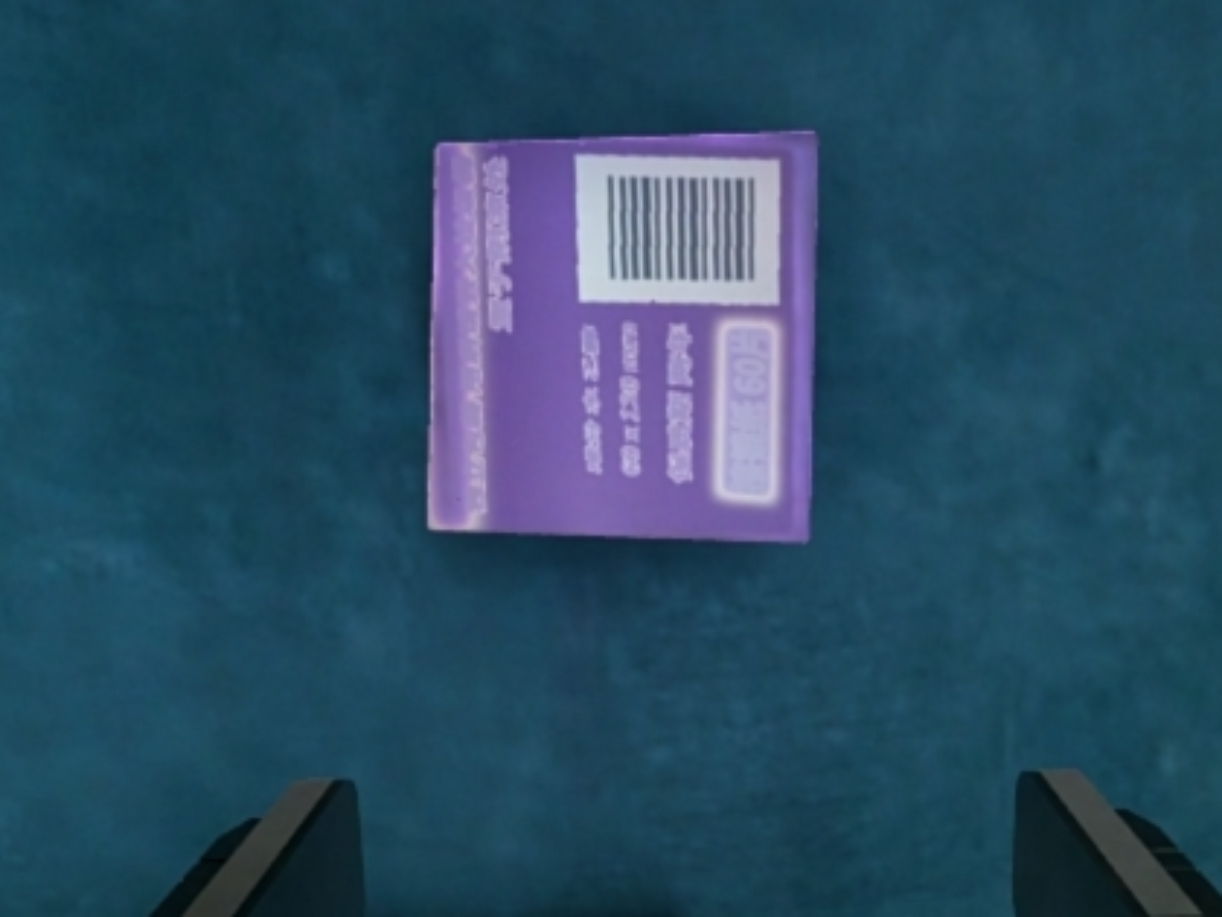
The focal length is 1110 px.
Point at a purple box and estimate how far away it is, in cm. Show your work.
Position in the image: (583, 304)
Edge pixels: (618, 534), (627, 136)
Size in the image = sqrt((627 - 618)^2 + (534 - 136)^2) = 398 px
True size: about 6.6 cm
Depth = focal length * true size / size in the image = 1110 * 6.6 / 398 = 18.4 cm
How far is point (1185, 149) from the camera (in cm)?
22.3
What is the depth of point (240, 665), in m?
0.246
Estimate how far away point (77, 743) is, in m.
0.250
